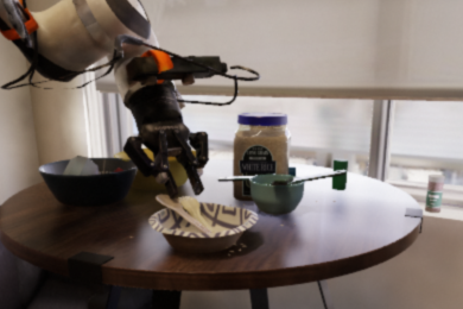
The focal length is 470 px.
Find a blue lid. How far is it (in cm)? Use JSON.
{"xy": [267, 118], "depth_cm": 82.6}
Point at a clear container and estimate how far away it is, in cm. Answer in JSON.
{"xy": [247, 161], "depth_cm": 84.7}
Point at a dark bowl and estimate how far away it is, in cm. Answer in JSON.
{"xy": [100, 184], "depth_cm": 79.1}
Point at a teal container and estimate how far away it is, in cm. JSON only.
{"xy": [266, 197], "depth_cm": 76.2}
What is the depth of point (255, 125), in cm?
83.1
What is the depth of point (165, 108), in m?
0.71
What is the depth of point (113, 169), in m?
0.93
